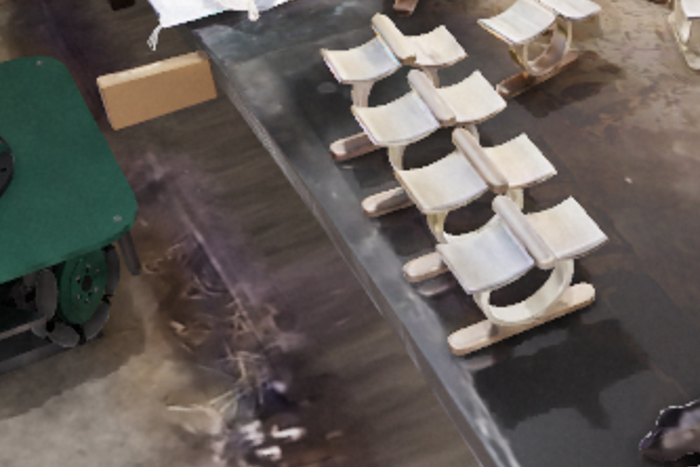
Input: I need the width of the light brown rectangular block located at (137, 87).
Output: It's about 5.5 centimetres across.
Input: distance from the crumpled dark grey scrap located at (673, 432) to the light brown rectangular block located at (137, 87)?
Output: Around 70.0 centimetres, point to point.
Input: Ranking the crumpled dark grey scrap located at (673, 432) and the light brown rectangular block located at (137, 87) by distance from the camera, which comes out farther?
Output: That's the light brown rectangular block.
